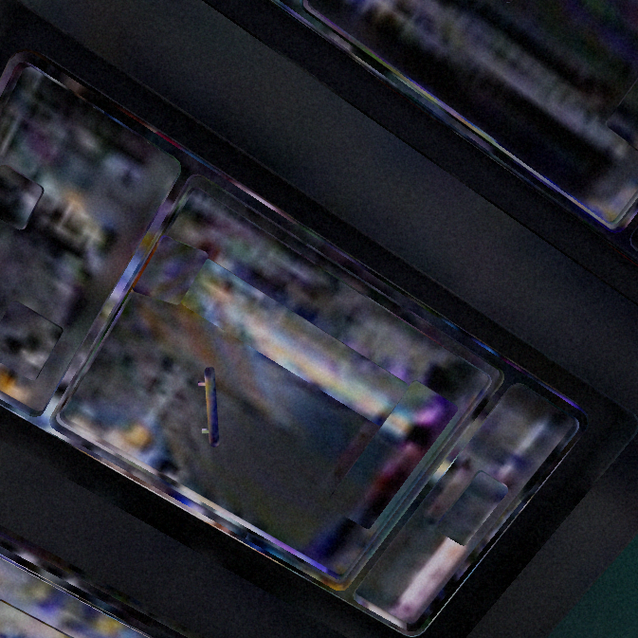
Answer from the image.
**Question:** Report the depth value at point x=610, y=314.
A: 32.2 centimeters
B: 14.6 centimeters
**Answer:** B

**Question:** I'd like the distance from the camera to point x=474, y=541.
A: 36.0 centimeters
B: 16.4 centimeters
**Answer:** B

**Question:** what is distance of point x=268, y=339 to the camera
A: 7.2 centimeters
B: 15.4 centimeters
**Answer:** B

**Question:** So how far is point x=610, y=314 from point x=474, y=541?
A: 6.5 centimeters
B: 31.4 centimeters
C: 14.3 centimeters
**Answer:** A

